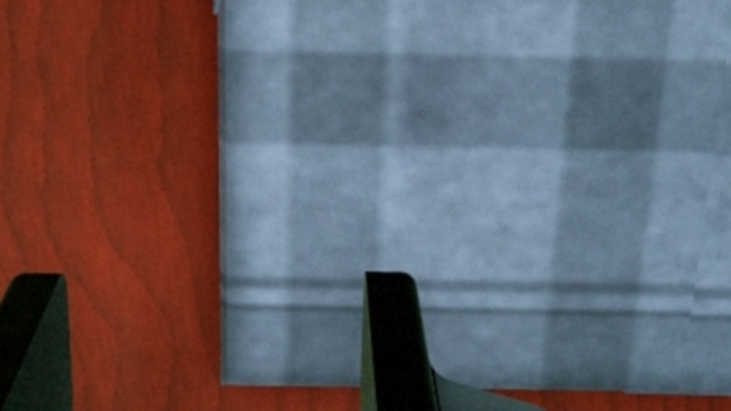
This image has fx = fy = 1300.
What depth does the camera see the spot at pixel x=370, y=176 at?
around 7.5 inches
What depth does the camera see the spot at pixel x=412, y=65 at?
around 7.3 inches
What depth does the camera see the spot at pixel x=481, y=92 at?
around 7.3 inches
What depth does the camera see the spot at pixel x=453, y=227 at?
around 7.7 inches
What depth does the camera see the spot at pixel x=561, y=34 at?
around 7.2 inches
What depth does the camera see the spot at pixel x=95, y=407 at?
around 8.2 inches
Between the spot at pixel x=481, y=92 and the spot at pixel x=370, y=176, how far is it?
around 0.8 inches
How far is the spot at pixel x=444, y=298 from me, looking through this camera?
around 7.8 inches
